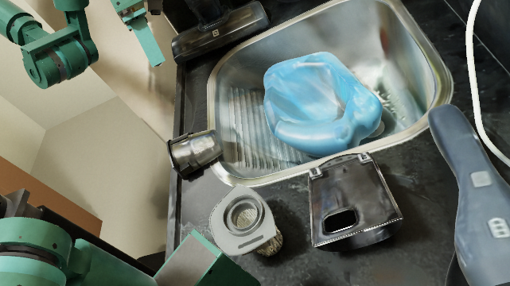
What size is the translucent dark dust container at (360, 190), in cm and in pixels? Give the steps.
Real size ≈ 13.0 cm
Opposite edges: (338, 155), (361, 247)
Size in the image = √((361 - 338)² + (247 - 155)²) = 95 px
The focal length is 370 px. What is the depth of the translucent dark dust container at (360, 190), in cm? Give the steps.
Depth = focal length · real size / size in the image = 370 · 13.0 / 95 = 50.6 cm
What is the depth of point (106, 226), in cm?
215.9
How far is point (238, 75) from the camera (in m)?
0.937
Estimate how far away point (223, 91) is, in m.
0.890
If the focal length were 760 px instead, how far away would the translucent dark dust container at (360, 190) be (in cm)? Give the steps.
Depth = focal length · real size / size in the image = 760 · 13.0 / 95 = 104.0 cm
